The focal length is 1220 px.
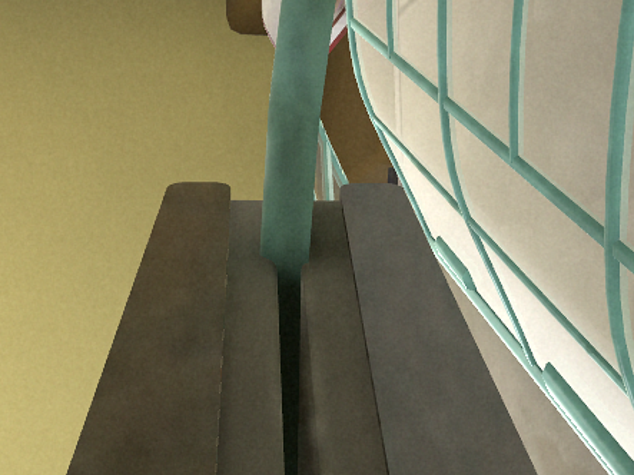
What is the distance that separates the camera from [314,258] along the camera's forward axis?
0.244ft

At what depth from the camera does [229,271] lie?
0.072 m

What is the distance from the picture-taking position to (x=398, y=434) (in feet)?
0.181

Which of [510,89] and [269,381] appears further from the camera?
[510,89]

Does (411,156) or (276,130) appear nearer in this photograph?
(276,130)

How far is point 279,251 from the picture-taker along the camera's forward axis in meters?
0.073

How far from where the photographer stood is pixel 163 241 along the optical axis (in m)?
0.075

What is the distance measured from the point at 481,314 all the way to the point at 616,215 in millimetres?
176

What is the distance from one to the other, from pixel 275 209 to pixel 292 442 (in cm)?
1.6

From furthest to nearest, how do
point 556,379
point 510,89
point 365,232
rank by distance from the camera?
1. point 556,379
2. point 510,89
3. point 365,232

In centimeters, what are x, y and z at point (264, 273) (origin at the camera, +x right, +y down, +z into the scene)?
(-0.3, 0.2, 7.2)

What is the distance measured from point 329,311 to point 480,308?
1.080 feet

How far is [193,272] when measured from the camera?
7.1cm

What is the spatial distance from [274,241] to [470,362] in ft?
0.055

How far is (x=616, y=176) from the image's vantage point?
0.220m

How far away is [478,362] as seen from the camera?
0.062 meters

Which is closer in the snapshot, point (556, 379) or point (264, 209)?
point (264, 209)

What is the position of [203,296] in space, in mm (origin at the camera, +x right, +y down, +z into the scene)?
(-6, 3, 68)

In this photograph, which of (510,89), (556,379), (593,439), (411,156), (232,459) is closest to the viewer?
(232,459)

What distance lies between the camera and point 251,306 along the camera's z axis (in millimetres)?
68

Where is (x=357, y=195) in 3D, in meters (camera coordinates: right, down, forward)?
(0.003, -0.003, 0.083)
